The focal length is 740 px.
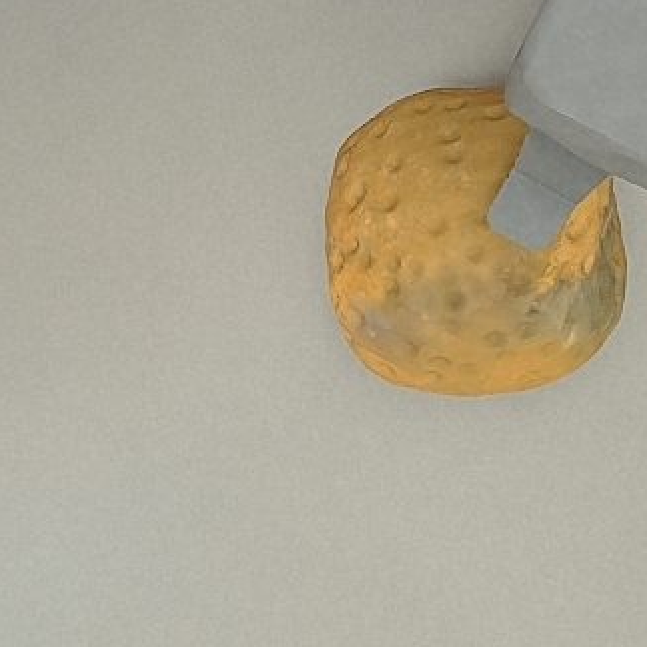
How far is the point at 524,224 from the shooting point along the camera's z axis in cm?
19.1

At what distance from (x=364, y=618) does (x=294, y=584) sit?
32 mm

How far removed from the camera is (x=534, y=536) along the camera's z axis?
0.290 m

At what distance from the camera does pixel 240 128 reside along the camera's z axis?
34.1 centimetres

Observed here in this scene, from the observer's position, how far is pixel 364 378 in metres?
0.312

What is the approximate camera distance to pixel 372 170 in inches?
9.86

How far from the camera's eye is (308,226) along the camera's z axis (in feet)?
1.076

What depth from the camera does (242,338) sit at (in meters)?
0.324

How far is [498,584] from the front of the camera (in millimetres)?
288

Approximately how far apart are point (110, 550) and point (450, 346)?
7.05 inches

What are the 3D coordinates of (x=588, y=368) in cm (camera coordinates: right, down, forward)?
(10.8, 1.9, 29.9)

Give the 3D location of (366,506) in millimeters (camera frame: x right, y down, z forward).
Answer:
(18, 77, 303)

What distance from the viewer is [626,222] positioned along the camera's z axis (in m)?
0.308

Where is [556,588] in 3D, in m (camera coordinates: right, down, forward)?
(0.093, 0.105, 0.284)

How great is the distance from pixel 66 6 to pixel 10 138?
68mm
